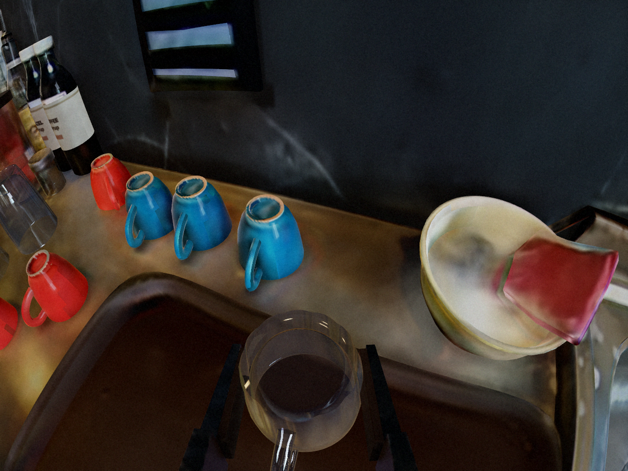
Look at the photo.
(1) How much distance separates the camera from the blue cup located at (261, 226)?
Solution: 9.7 in
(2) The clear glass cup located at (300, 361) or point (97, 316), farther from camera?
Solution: Point (97, 316)
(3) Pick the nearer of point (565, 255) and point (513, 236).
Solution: Point (565, 255)
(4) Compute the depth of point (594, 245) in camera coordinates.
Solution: 8.7 in
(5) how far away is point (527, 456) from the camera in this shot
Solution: 5.9 in
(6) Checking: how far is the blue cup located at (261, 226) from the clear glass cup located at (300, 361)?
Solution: 6.4 in
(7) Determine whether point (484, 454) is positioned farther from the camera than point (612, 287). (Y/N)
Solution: N
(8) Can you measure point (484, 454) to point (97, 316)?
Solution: 13.1 in
